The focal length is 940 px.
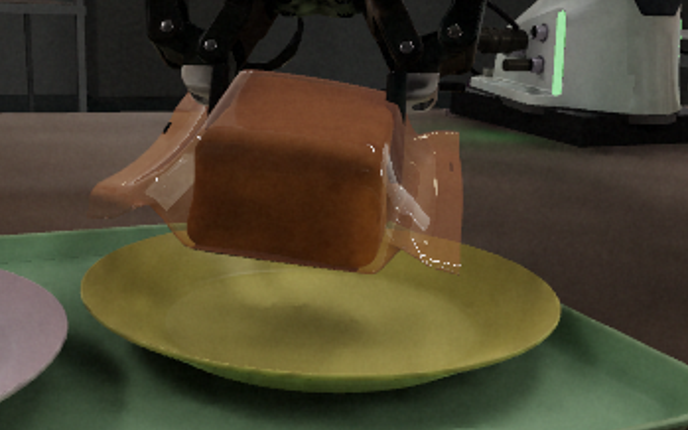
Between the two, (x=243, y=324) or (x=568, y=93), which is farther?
(x=568, y=93)

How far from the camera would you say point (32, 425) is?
28.2 cm

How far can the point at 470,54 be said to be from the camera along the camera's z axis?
1.197 feet

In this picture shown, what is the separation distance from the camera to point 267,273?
42.9 cm

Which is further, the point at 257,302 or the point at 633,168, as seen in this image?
the point at 633,168

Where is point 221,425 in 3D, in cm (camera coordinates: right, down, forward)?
(-3.8, 6.6, 28.9)

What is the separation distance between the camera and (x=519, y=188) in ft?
2.23

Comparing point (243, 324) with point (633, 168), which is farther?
point (633, 168)

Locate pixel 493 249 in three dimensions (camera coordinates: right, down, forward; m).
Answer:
(0.082, 0.019, 0.516)

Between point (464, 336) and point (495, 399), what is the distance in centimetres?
4.9

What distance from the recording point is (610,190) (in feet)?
2.26

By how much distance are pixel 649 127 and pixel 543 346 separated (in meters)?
0.56

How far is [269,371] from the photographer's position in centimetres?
28.1

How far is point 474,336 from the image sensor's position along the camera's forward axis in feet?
1.20

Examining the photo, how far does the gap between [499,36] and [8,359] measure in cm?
71.3

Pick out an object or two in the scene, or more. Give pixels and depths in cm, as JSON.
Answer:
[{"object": "bread pack", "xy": [225, 196], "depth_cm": 32.4}]

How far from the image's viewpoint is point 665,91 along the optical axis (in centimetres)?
87.1

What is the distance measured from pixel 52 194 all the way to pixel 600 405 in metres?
0.39
